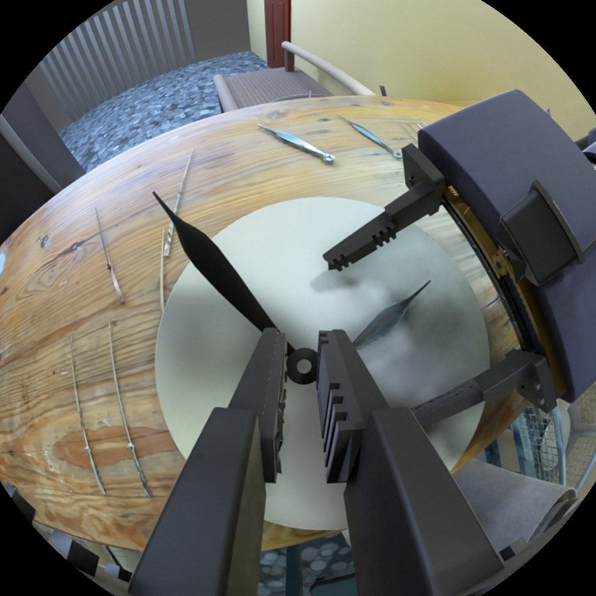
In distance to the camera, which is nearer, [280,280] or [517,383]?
[517,383]

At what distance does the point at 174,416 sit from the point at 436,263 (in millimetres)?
179

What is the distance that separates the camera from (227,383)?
0.112 meters

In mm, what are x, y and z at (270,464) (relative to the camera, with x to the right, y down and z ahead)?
(-4, 26, 31)

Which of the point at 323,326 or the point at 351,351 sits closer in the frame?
the point at 351,351

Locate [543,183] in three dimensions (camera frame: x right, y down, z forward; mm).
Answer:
(108, -50, 57)

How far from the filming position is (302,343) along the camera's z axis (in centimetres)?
12.0

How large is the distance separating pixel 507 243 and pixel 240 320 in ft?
0.397

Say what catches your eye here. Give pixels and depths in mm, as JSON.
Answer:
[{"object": "light blue mesh basket", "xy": [526, 429], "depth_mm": 345}]

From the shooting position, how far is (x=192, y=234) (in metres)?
0.079

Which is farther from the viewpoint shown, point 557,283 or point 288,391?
point 288,391

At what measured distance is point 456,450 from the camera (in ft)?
0.327

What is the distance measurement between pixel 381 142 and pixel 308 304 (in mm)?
209

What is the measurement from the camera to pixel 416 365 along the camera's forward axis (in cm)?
11.7

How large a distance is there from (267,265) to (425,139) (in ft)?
0.356

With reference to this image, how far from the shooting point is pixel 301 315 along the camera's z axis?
12.5 cm

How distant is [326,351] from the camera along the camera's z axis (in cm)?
5.4

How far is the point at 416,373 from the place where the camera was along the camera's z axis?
0.115m
